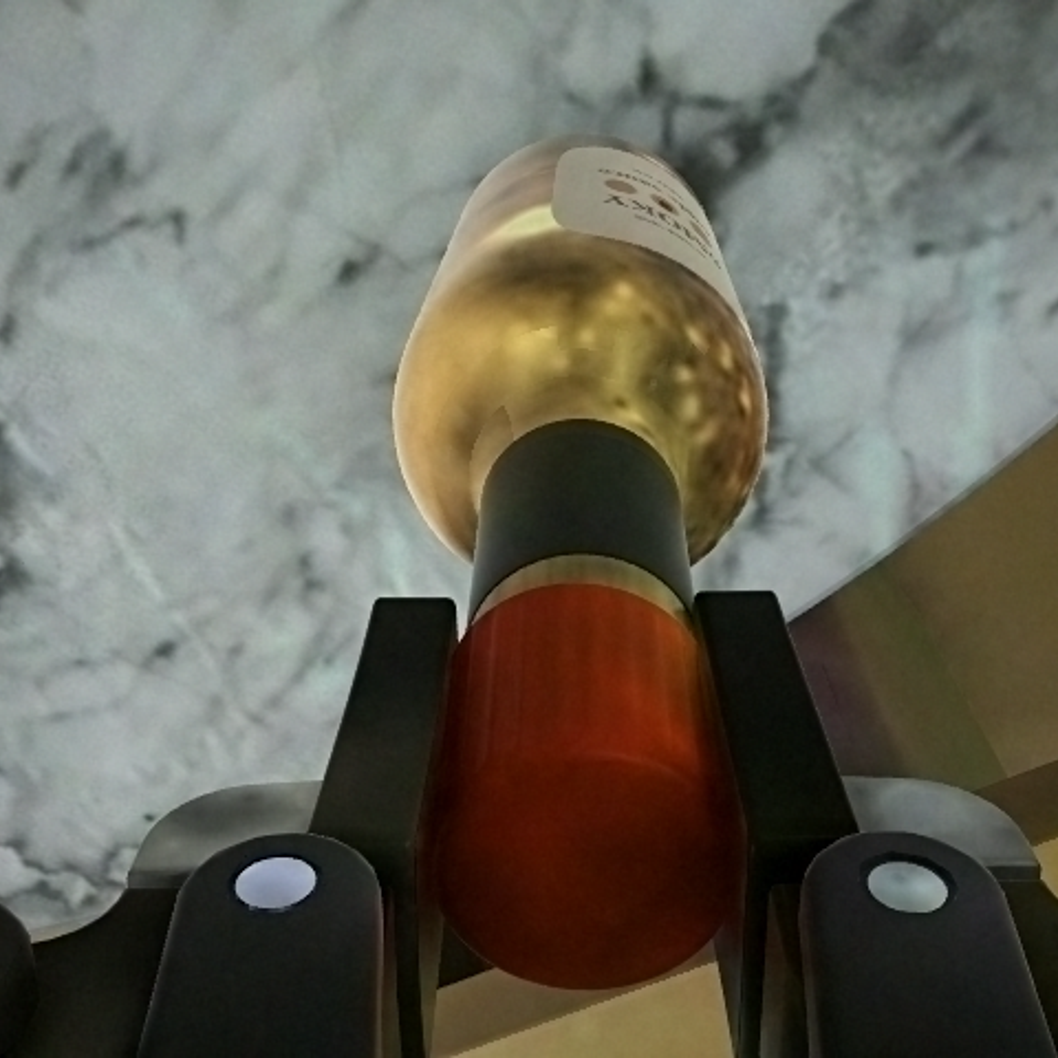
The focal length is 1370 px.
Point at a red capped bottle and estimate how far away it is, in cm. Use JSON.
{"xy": [567, 422], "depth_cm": 14.6}
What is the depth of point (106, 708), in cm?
34.0
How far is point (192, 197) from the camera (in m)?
0.281
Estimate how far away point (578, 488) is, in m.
0.130
